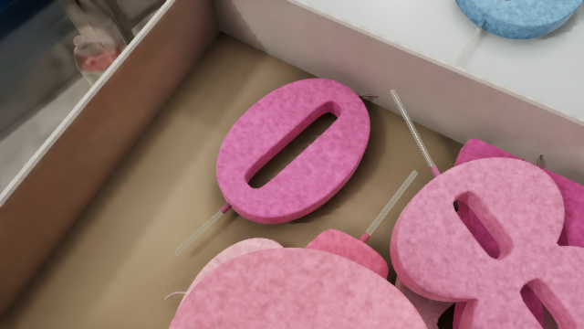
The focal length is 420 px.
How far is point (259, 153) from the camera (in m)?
0.177
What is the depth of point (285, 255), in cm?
10.9
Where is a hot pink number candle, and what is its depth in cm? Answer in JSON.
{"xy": [275, 118], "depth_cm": 18.4}
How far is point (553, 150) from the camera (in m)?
0.167
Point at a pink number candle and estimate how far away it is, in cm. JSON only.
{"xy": [522, 222], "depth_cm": 14.4}
